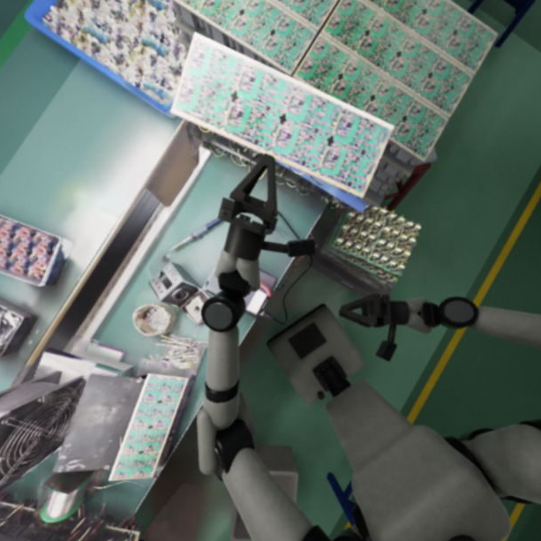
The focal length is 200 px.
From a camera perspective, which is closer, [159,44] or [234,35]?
[234,35]

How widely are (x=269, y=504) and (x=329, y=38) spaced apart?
80.9 centimetres

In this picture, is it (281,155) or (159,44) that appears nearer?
(281,155)

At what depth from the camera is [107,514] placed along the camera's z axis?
1.800 ft

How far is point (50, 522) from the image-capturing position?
0.47 m

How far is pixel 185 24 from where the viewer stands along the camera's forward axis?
0.47 m

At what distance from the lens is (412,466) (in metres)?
0.27

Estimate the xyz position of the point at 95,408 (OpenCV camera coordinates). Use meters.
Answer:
(-0.440, 0.366, 0.499)

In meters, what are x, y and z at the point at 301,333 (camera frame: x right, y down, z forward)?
(0.209, 0.421, 1.167)

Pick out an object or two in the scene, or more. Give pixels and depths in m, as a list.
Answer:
- green circuit board (354, 141): 0.288 m
- soldering iron holder (179, 281): 0.565 m
- small metal components (0, 324): 0.503 m

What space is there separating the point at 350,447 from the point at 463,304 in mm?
411

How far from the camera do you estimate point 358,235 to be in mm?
993

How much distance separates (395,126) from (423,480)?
0.61 metres

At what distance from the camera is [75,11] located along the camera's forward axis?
61.8 cm

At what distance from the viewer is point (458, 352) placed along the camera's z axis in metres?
1.30

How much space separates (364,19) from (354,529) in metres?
0.92

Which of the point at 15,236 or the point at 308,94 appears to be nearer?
the point at 308,94

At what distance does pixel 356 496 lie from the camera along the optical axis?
0.958ft
